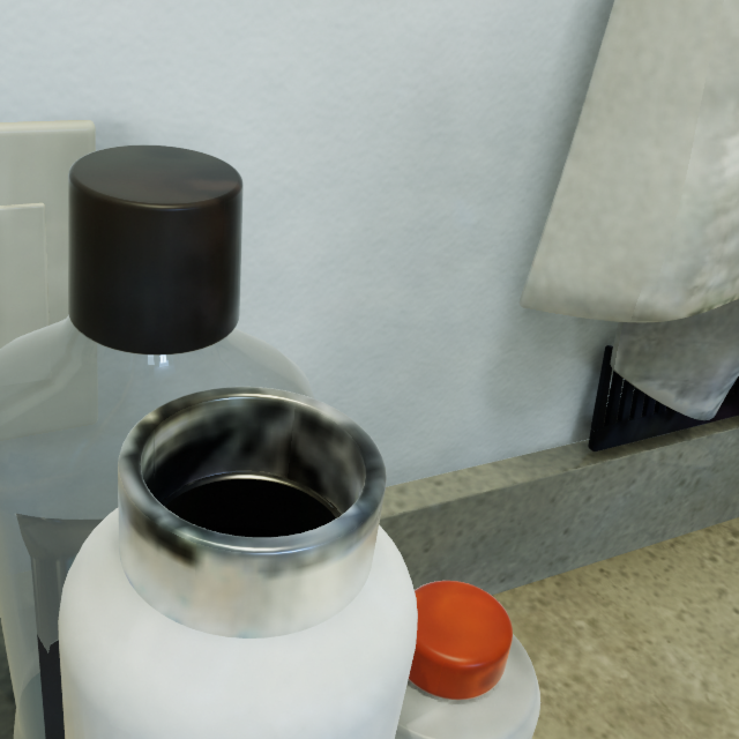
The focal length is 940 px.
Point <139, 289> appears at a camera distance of 23.4 cm.
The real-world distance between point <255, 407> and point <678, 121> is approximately 21.5 cm.
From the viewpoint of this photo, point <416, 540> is 44.8 cm away.
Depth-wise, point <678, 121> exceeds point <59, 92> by 4.9 cm.
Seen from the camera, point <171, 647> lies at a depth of 16.4 cm.
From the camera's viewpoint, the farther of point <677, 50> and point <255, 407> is point <677, 50>.
